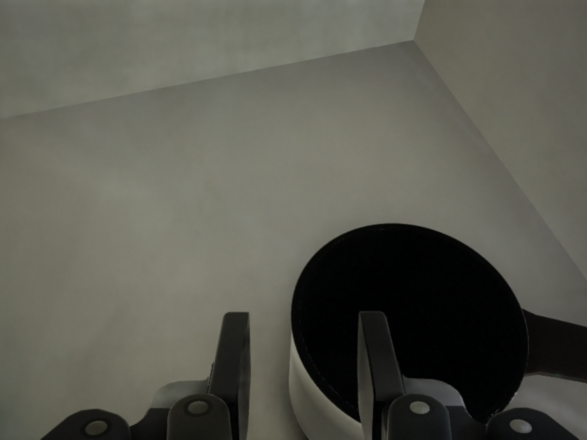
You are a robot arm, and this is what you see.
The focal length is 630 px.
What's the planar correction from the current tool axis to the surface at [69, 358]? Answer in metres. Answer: Go 0.092 m to the left and 0.050 m down.
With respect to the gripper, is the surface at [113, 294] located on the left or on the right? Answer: Going by the photo, left.
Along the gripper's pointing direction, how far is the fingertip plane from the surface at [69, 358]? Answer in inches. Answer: Looks like 2.7 in.
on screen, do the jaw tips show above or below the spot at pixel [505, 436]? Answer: In the picture, the jaw tips are above the spot at pixel [505, 436].
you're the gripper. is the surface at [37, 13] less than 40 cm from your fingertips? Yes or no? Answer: yes
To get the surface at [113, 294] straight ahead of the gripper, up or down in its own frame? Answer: Shift down.
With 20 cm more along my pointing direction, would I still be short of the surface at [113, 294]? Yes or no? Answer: no
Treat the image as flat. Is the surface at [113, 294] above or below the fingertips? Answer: The surface at [113, 294] appears above the fingertips in the image.
